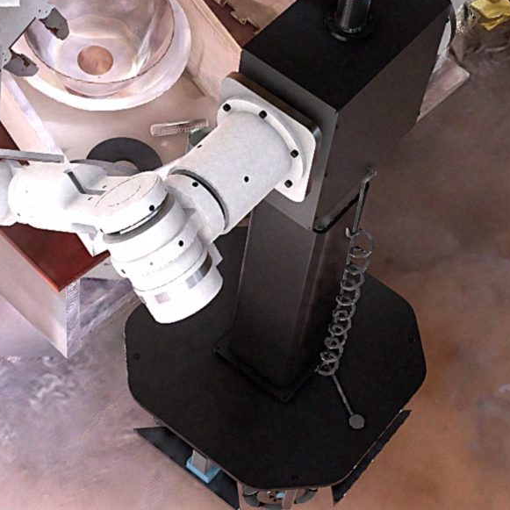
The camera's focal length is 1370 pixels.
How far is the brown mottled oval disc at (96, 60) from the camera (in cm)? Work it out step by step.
True span ≈ 7.0 cm
Opposite edges: (77, 60), (113, 60)
Span in pixels = 113 - 77 = 36 px
Distance = focal length * true span / span in pixels = 1370 * 7.0 / 36 = 266.4 cm
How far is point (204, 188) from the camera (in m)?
1.773
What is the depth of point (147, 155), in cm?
260.7
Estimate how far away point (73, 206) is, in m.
1.795
